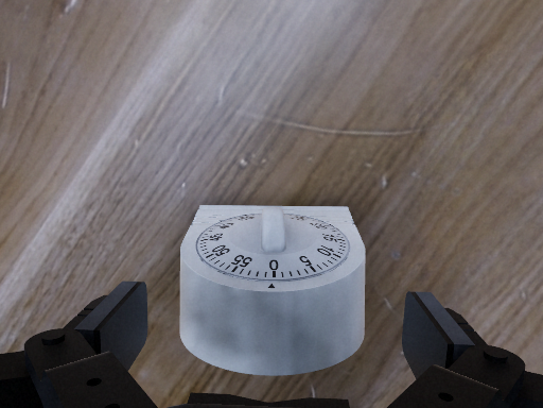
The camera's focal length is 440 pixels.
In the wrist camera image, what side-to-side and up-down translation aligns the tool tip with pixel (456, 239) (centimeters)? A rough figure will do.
Jog 9cm to the right and 0cm up.
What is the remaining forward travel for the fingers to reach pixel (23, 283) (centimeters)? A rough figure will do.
Pixel (23, 283) is 8cm ahead.
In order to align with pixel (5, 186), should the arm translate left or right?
For pixel (5, 186), it's left.
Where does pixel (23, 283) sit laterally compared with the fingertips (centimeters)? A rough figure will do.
Just about 14cm to the left.
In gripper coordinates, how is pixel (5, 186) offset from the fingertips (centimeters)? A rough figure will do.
Move the gripper 14cm to the left, 3cm up and 8cm forward.
